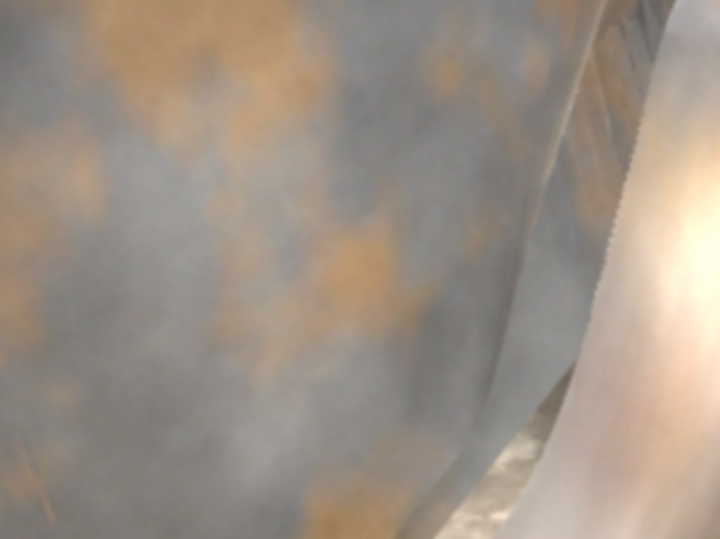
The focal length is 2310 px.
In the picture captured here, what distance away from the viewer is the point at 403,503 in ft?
1.678

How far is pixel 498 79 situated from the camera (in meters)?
0.497

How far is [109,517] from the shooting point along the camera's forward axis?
1.600 ft

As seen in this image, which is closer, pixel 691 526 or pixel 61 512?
pixel 61 512

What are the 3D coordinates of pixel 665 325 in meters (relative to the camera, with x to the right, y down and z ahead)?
(0.071, 0.013, 0.537)

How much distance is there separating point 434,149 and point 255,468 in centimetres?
7.7

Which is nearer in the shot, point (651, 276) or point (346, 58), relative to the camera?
point (346, 58)

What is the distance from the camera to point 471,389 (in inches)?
20.22

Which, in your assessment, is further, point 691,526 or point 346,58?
point 691,526

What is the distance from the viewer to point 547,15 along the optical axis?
503mm

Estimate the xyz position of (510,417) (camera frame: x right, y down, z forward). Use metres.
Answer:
(0.034, 0.034, 0.527)

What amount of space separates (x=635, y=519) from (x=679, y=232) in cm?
7.3

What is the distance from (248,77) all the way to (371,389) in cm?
7.9

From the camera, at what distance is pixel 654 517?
52.1cm

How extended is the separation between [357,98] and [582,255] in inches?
3.45

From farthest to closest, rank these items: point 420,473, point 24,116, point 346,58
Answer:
point 420,473
point 346,58
point 24,116

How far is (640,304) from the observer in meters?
0.539

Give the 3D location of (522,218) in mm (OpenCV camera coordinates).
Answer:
(36, -11, 517)

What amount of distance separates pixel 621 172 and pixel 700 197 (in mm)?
20

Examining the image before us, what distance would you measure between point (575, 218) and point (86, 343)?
0.132 m

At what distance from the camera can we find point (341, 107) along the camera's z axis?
0.474 meters

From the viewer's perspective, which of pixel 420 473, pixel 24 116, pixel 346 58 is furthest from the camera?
pixel 420 473

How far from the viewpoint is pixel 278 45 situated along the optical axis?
18.18 inches
